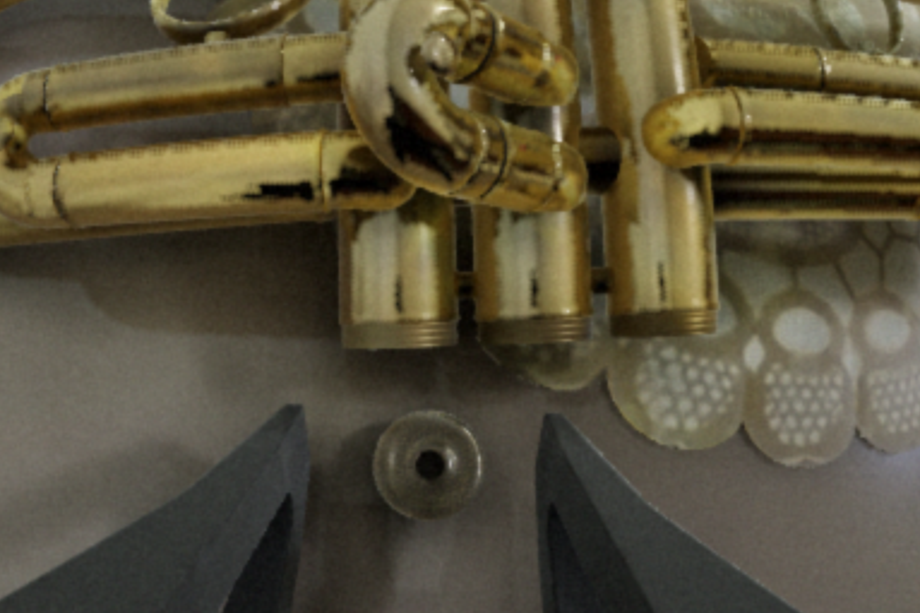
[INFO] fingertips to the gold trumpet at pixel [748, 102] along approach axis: 0.8 inches.
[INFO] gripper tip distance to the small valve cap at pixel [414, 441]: 0.6 inches.
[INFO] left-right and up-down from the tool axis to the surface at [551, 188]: 0.8 inches right, 1.5 inches up.
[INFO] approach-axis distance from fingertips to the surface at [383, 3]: 0.4 inches.
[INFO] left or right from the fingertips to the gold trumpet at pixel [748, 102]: Right.
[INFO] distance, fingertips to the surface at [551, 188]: 1.8 inches.
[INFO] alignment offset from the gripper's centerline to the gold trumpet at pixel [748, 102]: 2.1 inches right, 2.1 inches up.
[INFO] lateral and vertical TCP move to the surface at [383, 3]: 0.2 inches left, 2.7 inches up.
